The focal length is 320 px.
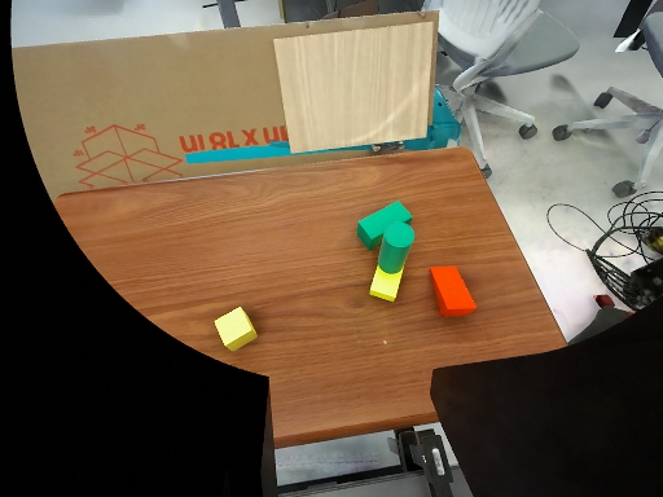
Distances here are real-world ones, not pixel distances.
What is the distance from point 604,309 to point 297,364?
3.929 ft

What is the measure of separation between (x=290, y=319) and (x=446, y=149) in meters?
0.333

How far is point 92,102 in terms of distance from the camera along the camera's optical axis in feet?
1.450

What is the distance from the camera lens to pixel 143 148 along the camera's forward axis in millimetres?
478

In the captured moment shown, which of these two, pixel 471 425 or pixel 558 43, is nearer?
pixel 471 425

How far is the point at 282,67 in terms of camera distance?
44.3 centimetres

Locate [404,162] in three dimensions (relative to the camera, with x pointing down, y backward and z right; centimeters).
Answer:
(-12.4, -46.3, 10.6)

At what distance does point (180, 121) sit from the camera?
465mm

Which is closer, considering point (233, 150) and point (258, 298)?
point (258, 298)

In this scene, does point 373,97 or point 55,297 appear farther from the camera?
point 373,97

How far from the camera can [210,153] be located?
491 millimetres

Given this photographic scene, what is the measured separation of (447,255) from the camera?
389 mm

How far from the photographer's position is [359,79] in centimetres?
46.0

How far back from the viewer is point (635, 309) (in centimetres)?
107.5

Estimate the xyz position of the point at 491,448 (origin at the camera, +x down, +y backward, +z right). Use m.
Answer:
(0.046, -0.074, 0.037)

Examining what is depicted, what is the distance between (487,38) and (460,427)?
1229mm

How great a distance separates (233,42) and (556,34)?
4.109 feet
